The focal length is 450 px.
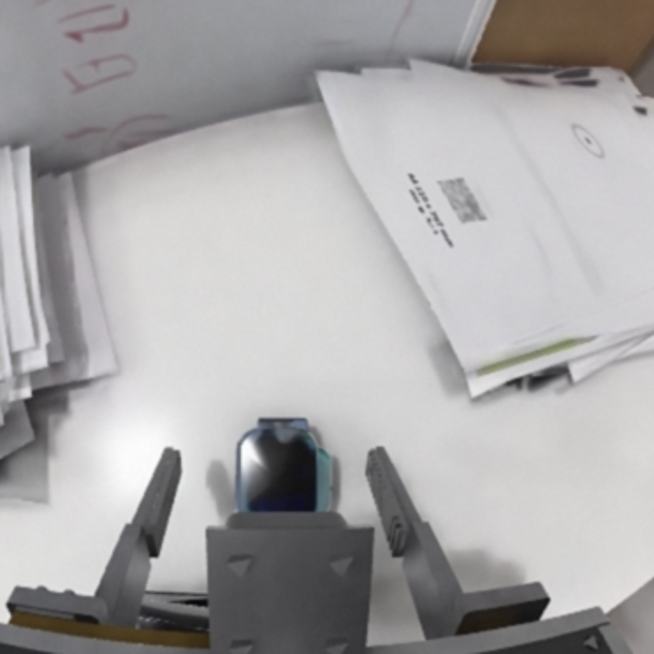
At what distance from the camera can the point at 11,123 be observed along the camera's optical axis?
212 mm

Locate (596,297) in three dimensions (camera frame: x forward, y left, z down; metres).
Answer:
(0.262, -0.176, -0.025)

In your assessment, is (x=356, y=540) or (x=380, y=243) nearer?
(x=356, y=540)

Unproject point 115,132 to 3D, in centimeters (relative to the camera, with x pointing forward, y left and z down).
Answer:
(26.4, 13.5, -13.6)

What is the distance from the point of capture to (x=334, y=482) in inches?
8.72

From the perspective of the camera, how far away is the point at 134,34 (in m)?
0.204

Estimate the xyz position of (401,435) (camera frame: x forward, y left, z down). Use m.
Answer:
(0.234, -0.040, 0.056)

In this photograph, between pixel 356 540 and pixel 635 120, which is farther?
pixel 635 120

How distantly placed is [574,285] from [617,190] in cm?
12.1

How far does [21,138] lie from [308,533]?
0.292 meters

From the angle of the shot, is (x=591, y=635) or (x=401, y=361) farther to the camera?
(x=401, y=361)

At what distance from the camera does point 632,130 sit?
34.1 cm

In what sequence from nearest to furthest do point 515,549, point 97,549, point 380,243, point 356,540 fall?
1. point 356,540
2. point 97,549
3. point 515,549
4. point 380,243

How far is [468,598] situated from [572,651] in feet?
0.097

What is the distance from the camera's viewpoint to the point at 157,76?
0.784 ft

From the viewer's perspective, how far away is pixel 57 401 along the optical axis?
0.710 ft

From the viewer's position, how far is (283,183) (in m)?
0.280

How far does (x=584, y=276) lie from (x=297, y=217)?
7.38 inches

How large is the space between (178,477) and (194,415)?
5.8 centimetres

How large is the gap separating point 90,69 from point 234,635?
0.915ft

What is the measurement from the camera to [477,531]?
0.221 meters

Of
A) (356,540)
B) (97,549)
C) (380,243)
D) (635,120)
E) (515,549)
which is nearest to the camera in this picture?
(356,540)

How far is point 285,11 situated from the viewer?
0.755 feet
